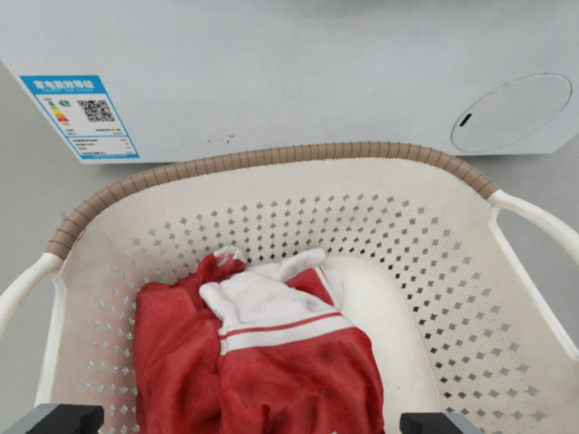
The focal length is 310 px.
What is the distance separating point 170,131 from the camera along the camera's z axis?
32.3cm

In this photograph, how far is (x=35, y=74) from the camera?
252 millimetres

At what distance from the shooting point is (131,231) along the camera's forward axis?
0.22 m

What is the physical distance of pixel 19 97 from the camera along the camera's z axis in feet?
1.47

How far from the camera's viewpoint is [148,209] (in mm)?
213

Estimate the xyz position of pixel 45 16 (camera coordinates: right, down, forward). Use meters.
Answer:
(-0.178, -0.146, 0.217)

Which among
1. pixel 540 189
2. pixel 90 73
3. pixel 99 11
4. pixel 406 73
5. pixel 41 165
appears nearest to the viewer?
pixel 99 11

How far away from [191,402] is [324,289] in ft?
0.48

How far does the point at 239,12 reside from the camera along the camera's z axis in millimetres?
232

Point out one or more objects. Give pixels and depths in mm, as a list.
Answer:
- laundry basket [315, 173]: 237 mm
- washer filter cap [505, 122]: 363 mm

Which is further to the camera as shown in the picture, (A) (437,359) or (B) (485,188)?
(A) (437,359)

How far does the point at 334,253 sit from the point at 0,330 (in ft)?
0.89

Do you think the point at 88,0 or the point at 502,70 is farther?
the point at 502,70

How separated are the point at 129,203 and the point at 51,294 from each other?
0.19 metres

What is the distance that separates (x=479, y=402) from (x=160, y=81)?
36.5 cm

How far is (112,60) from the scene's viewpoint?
250 mm

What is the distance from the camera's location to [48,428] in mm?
63

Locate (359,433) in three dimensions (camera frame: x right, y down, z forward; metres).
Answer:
(0.042, 0.132, 0.188)
